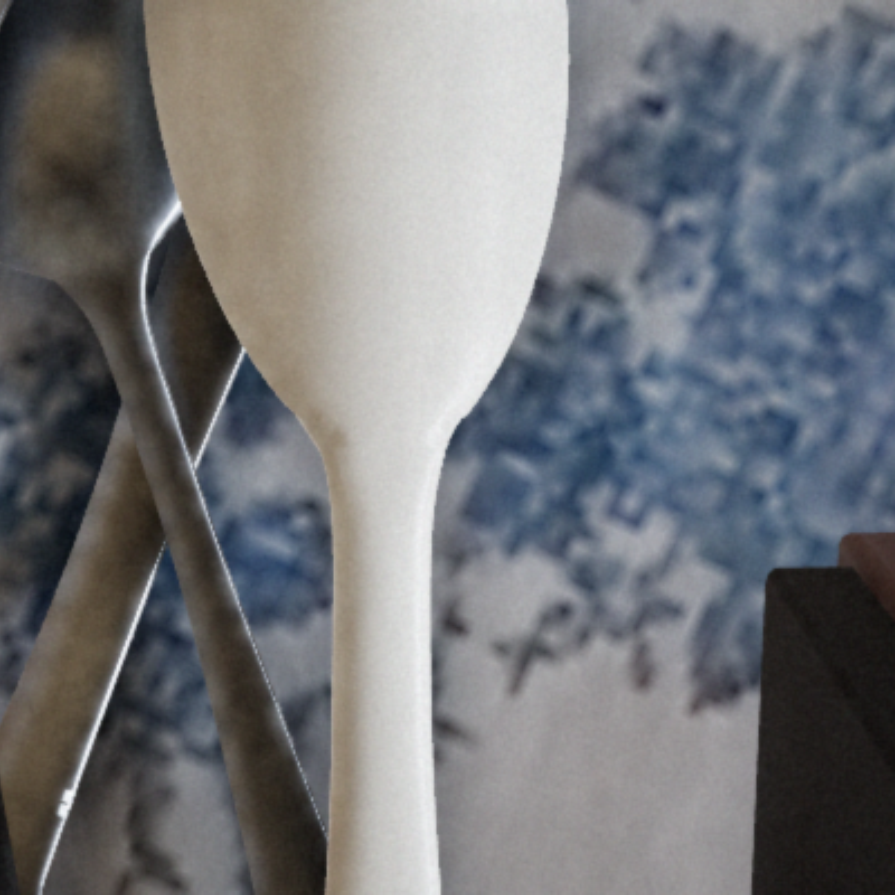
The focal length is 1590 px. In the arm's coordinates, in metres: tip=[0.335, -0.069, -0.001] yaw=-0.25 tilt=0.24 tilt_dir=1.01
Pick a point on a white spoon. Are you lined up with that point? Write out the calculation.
White spoon: pixel (379, 130)
Going straight down, the gripper lands at: (350, 656)
Error right in the picture: about 0.003 m
Error up in the picture: about 0.037 m
Picture right, in the arm's axes = (cos(yaw), sin(yaw)) = (cos(-0.25), sin(-0.25)) = (0.969, -0.247)
Picture up, in the arm's axes = (-sin(yaw), cos(yaw)) = (0.247, 0.969)
Move = error right * picture right + error up * picture up = 0.003 * (0.969, -0.247) + 0.037 * (0.247, 0.969) = (0.012, 0.035) m
Goal = tip + move = (0.335, -0.069) + (0.012, 0.035) = (0.347, -0.034) m
Length of the move = sqrt(0.012^2 + 0.035^2) = 0.037 m
Lined up (within 0.02 m)? 0.037 >= 0.02, so no
